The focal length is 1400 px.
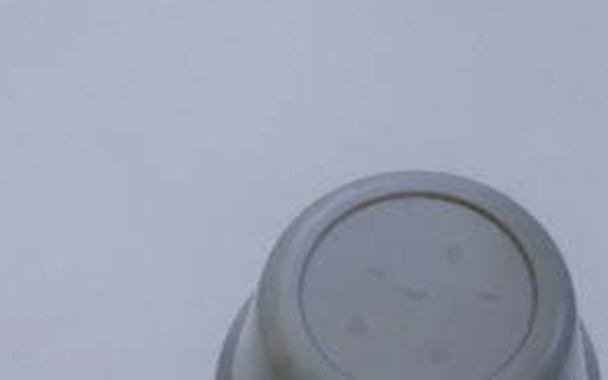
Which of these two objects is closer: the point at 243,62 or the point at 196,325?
the point at 196,325

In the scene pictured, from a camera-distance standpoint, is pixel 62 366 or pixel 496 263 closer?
pixel 496 263

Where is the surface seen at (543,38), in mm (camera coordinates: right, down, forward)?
(39, -25, 227)

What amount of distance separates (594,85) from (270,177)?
0.178 feet

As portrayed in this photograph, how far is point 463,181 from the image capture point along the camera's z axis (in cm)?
12.9

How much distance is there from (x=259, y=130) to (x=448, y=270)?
3.86 inches

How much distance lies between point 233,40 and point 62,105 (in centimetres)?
2.9

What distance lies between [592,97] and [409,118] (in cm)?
3.0

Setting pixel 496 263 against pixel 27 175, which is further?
pixel 27 175

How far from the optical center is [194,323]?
201mm

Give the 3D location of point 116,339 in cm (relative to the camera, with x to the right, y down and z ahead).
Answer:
(-2.7, 2.1, 20.0)

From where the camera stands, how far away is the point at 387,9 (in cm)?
23.1

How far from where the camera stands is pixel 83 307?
8.00 inches

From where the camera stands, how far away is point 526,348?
0.120 metres

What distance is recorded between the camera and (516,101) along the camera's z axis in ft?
0.724

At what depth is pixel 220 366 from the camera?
0.140 metres

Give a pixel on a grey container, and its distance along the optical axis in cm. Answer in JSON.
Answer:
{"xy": [463, 366], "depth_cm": 11.9}

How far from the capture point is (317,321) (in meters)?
0.122
